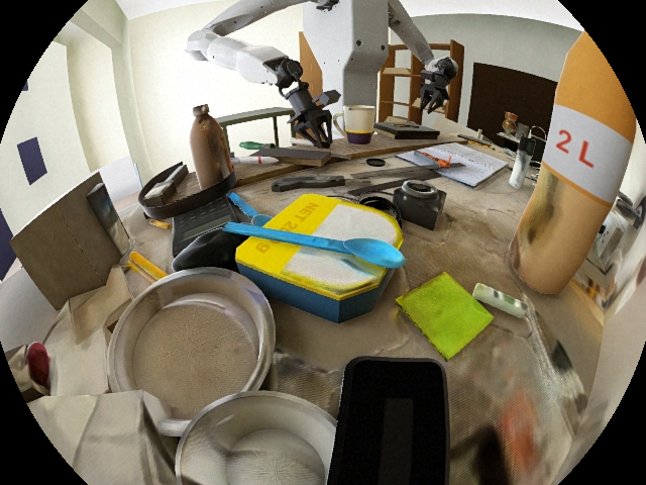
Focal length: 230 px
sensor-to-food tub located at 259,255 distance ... 8.1 in
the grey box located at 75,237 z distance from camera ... 6.2 in
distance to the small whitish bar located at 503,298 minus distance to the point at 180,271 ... -1.3 in
